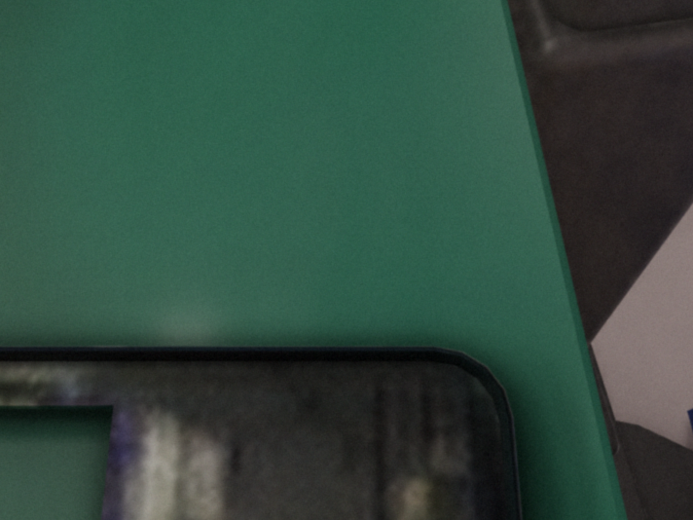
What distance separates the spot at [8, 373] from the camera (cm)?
Looks like 13.0 cm.
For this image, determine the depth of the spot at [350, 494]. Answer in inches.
Depth: 4.9 in.
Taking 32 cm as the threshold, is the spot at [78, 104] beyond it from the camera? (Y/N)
N
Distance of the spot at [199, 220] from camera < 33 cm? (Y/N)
Y
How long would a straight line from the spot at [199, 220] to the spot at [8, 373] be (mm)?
I get 39 mm.
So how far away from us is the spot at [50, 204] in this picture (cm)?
15.2 cm from the camera.
